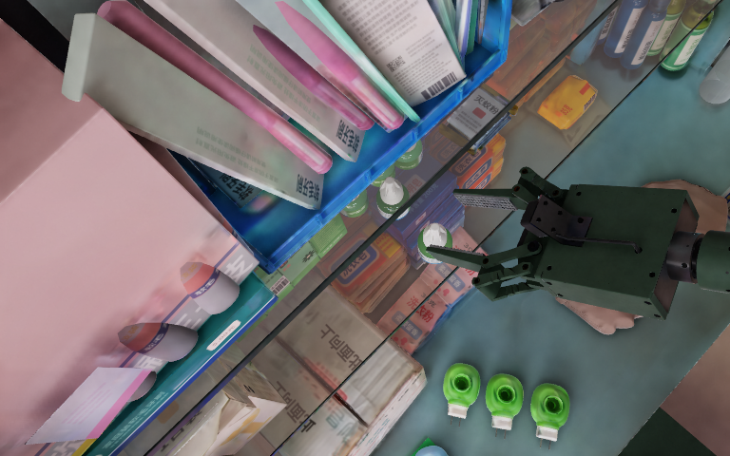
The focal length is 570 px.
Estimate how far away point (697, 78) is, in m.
1.01
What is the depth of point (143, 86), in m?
0.22
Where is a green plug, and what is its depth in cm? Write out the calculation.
Pixel: (461, 395)
Opposite edges: (461, 362), (461, 417)
Size in the image = 417 - 362 = 55 px
Physical size ≈ 7.9 cm
Depth = focal length × physical size / size in the image = 570 × 7.9 / 55 = 81.9 cm
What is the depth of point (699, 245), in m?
0.41
